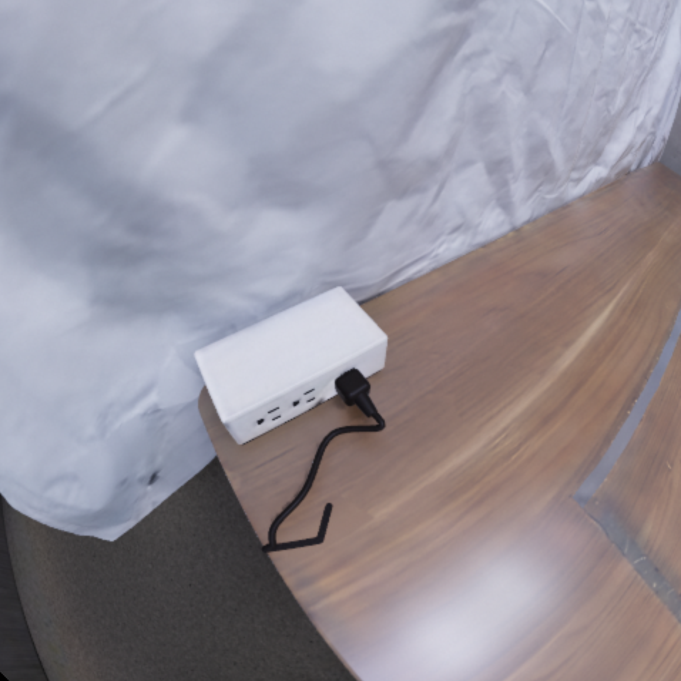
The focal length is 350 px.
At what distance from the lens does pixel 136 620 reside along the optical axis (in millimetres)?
745

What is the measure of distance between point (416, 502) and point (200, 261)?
0.225 metres

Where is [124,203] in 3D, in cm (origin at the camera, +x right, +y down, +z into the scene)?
(-11.7, -7.0, 15.5)

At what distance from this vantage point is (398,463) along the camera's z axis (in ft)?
0.839

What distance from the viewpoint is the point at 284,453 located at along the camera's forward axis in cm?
26.2

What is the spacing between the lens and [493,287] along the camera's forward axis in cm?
36.9

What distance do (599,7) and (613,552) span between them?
1.875 ft

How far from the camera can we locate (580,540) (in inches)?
7.93

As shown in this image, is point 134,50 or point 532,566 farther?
point 532,566

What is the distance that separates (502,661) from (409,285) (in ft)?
1.180

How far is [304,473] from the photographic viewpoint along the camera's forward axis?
0.252 m

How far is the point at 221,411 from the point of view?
0.761 ft

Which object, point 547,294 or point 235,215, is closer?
point 235,215

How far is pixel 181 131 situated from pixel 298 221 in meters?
0.106

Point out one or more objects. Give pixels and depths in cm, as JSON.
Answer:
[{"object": "white power outlet box", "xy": [240, 365], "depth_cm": 25.6}]

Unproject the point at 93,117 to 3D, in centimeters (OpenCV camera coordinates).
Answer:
(-11.4, -9.6, 10.9)

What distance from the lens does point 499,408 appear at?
0.918 ft

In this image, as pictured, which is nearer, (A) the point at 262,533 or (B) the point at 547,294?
(A) the point at 262,533
